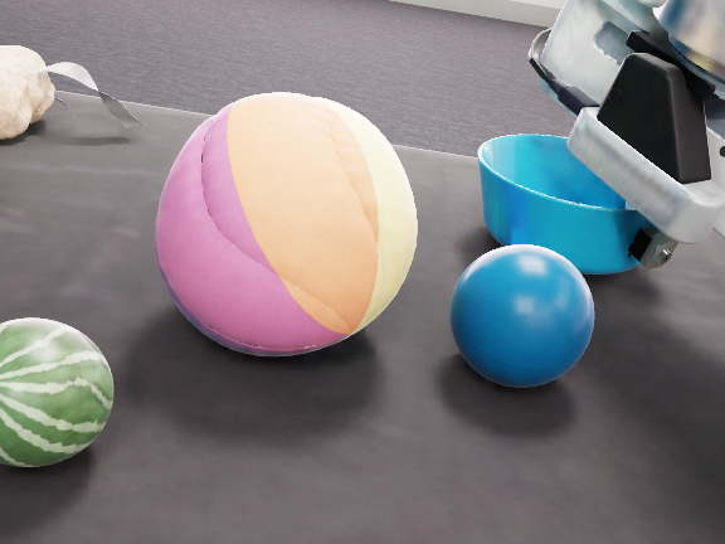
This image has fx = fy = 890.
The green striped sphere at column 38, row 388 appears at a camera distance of 11 inches.
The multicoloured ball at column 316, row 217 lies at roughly 13 inches from the camera.
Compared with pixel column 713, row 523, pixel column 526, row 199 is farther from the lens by 6 inches.
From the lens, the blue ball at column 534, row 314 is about 14 inches away.
